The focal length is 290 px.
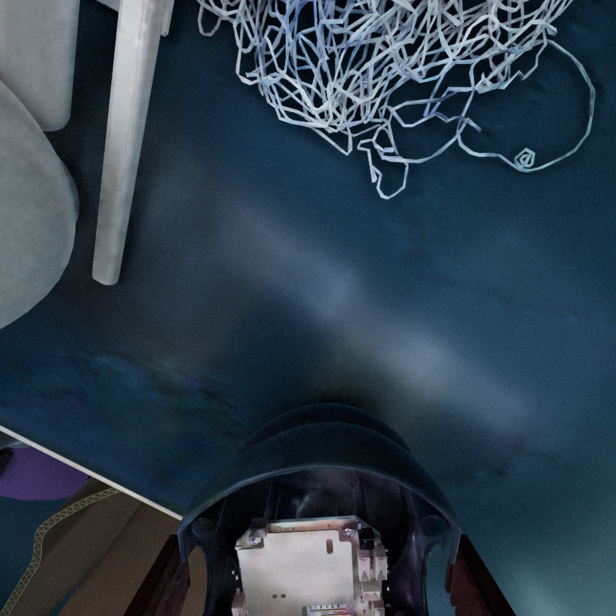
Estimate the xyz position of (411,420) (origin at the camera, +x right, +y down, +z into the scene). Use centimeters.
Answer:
(6.3, 6.9, 17.0)

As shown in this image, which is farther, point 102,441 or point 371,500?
point 102,441

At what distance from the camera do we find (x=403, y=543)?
4.52 inches

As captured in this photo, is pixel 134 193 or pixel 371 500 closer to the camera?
pixel 371 500

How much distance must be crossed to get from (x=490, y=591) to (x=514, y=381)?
11.6 centimetres

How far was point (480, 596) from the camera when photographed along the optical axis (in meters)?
0.08

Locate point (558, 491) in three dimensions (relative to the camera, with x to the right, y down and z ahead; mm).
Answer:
(162, 119, 176)

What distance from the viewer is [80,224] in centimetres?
15.5

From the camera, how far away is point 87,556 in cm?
45.4

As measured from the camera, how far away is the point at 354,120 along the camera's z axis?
0.472ft

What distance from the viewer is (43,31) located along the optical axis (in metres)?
0.11

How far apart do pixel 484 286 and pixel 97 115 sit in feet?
0.71

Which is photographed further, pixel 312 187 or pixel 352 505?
pixel 312 187

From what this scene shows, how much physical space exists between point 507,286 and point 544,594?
0.23 meters

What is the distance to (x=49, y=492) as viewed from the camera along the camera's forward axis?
688mm

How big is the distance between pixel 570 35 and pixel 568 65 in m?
0.01

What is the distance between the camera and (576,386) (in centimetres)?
16.4
